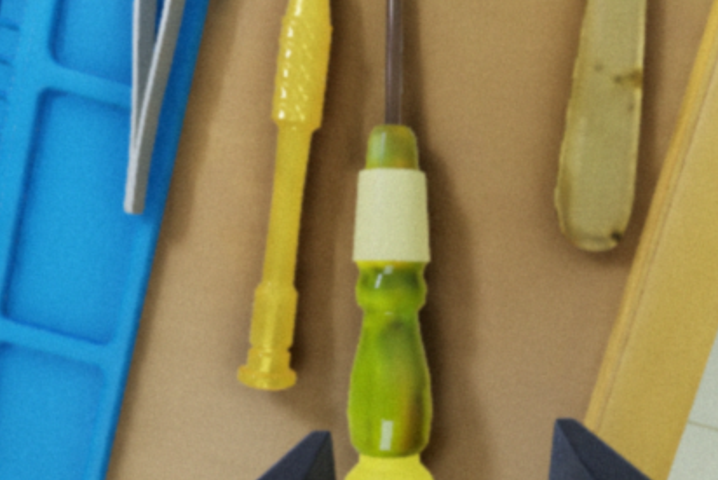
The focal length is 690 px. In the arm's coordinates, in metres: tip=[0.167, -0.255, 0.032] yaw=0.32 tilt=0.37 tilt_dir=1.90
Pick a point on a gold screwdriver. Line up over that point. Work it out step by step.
Gold screwdriver: at (304, 102)
Spot straight below the gripper: (440, 370)
Gap right in the image ≈ -0.030 m
Gap up in the image ≈ 0.060 m
Image right, in the arm's axes = (cos(yaw), sin(yaw)) = (cos(0.32), sin(0.32)) = (0.949, 0.315)
Image up, in the arm's axes = (-sin(yaw), cos(yaw)) = (-0.315, 0.949)
Move = gap right * image right + gap up * image up = -0.030 * (0.949, 0.315) + 0.060 * (-0.315, 0.949) = (-0.047, 0.047) m
Target = tip + move = (0.167, -0.255) + (-0.047, 0.047) = (0.120, -0.208) m
Length of the move = sqrt((-0.047)^2 + 0.047^2) = 0.066 m
Already lined up (within 0.02 m)? 0.066 >= 0.02, so no
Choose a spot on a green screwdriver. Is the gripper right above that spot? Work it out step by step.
Green screwdriver: at (386, 205)
Spot straight below the gripper: (440, 370)
Gap right in the image ≈ -0.011 m
Gap up in the image ≈ 0.039 m
Image right, in the arm's axes = (cos(yaw), sin(yaw)) = (cos(0.32), sin(0.32)) = (0.949, 0.315)
Image up, in the arm's axes = (-sin(yaw), cos(yaw)) = (-0.315, 0.949)
Move = gap right * image right + gap up * image up = -0.011 * (0.949, 0.315) + 0.039 * (-0.315, 0.949) = (-0.023, 0.034) m
Target = tip + move = (0.167, -0.255) + (-0.023, 0.034) = (0.144, -0.221) m
Length of the move = sqrt((-0.023)^2 + 0.034^2) = 0.041 m
Lined up (within 0.02 m)? 0.041 >= 0.02, so no
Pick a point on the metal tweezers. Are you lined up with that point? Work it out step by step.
Metal tweezers: at (154, 81)
Spot straight below the gripper: (440, 370)
Gap right in the image ≈ -0.061 m
Gap up in the image ≈ 0.064 m
Image right, in the arm's axes = (cos(yaw), sin(yaw)) = (cos(0.32), sin(0.32)) = (0.949, 0.315)
Image up, in the arm's axes = (-sin(yaw), cos(yaw)) = (-0.315, 0.949)
Move = gap right * image right + gap up * image up = -0.061 * (0.949, 0.315) + 0.064 * (-0.315, 0.949) = (-0.078, 0.042) m
Target = tip + move = (0.167, -0.255) + (-0.078, 0.042) = (0.089, -0.213) m
Length of the move = sqrt((-0.078)^2 + 0.042^2) = 0.089 m
Lined up (within 0.02 m)? 0.089 >= 0.02, so no
